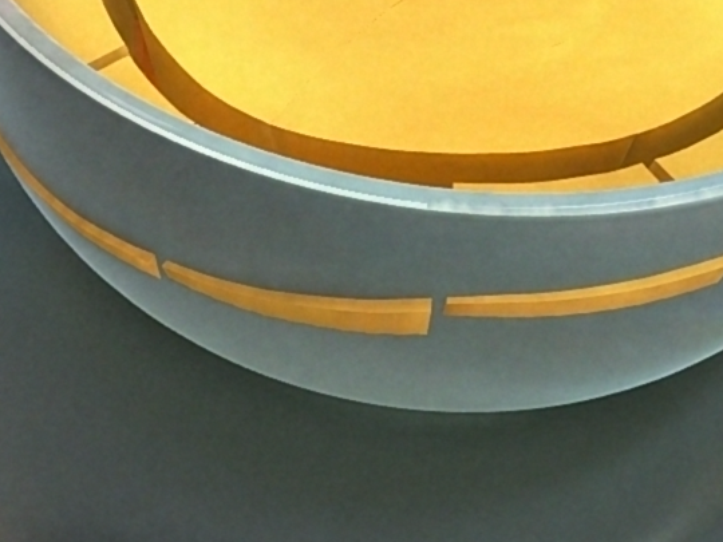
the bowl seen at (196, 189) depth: 13.7 inches.
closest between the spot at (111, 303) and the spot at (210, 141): The spot at (210, 141).
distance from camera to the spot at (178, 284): 14.3 inches.
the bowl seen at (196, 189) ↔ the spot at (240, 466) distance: 2.1 inches.
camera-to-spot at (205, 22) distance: 14.9 inches.
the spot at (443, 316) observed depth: 13.9 inches.
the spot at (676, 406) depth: 15.9 inches.
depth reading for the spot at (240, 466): 15.4 inches.
